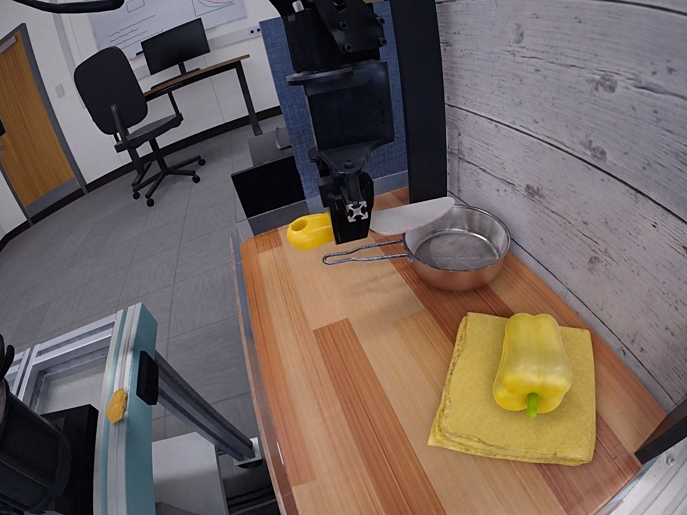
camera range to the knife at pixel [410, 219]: 226 millimetres
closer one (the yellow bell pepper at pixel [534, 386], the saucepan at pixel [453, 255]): the yellow bell pepper
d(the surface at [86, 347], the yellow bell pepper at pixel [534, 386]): 438 millimetres
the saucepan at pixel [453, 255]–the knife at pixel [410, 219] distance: 95 millimetres
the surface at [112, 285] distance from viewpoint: 1306 millimetres
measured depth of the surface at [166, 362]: 397 millimetres
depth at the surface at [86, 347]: 297 millimetres
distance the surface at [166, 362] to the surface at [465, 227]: 421 millimetres
